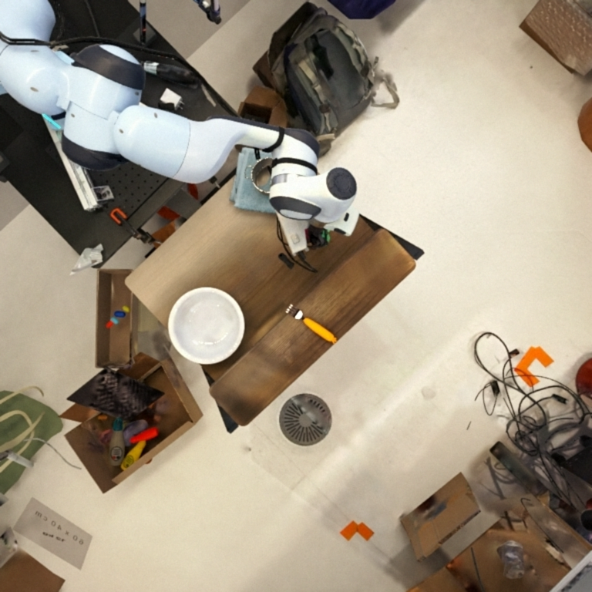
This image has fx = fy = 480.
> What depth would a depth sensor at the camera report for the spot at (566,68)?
2.05 m
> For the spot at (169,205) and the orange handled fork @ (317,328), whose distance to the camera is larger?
The spot at (169,205)
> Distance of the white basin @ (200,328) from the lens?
1.38 m
